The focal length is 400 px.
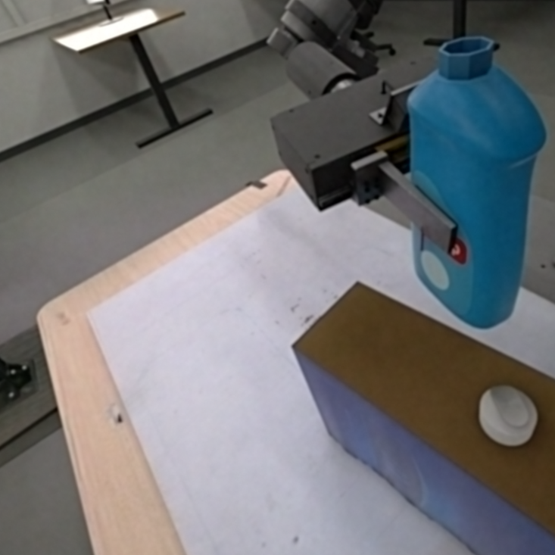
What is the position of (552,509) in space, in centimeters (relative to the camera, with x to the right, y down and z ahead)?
(15.4, 12.9, 22.2)

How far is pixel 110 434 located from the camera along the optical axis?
0.559 metres

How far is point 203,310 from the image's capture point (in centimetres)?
65.8

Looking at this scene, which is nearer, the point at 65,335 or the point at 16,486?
the point at 65,335

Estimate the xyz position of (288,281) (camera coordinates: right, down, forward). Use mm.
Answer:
(20, 4, 650)

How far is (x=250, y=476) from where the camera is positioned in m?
0.456

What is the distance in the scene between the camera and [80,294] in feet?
2.619

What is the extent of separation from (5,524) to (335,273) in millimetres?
1259

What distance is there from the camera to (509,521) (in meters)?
0.247

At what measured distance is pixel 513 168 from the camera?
0.631 ft

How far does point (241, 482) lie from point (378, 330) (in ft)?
0.804

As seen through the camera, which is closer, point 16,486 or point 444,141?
point 444,141

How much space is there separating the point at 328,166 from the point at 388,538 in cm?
34.0

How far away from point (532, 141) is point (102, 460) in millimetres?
570

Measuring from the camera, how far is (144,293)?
731 millimetres

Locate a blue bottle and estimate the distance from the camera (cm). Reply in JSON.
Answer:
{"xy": [461, 102], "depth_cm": 18.8}

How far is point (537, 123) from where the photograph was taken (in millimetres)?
183

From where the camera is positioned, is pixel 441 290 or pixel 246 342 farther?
pixel 246 342
